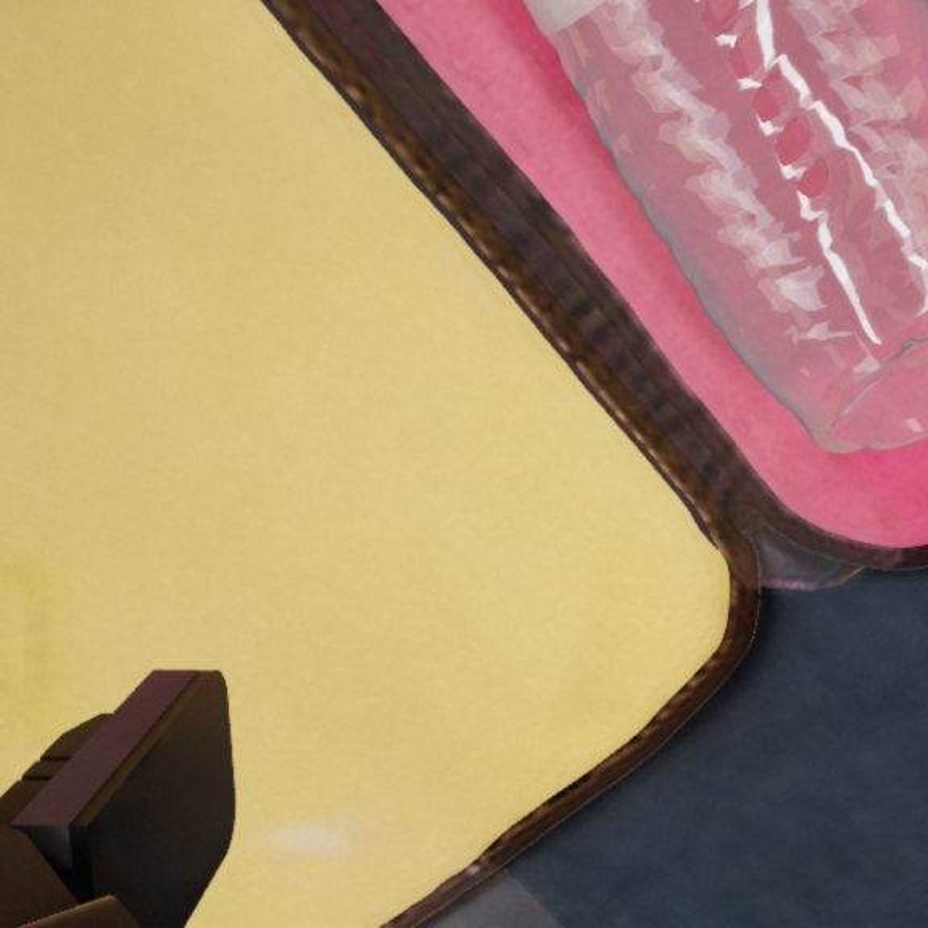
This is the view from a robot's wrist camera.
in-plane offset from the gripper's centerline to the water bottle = right: 35 millimetres and up: 53 millimetres
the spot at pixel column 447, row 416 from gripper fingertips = 178 millimetres
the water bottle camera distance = 237 millimetres
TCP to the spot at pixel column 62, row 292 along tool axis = 162 millimetres
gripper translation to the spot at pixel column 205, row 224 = left: 96 millimetres, up: 49 millimetres and forward: 162 millimetres
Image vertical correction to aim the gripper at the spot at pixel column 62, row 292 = up
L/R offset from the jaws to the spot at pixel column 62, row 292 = left: 131 millimetres
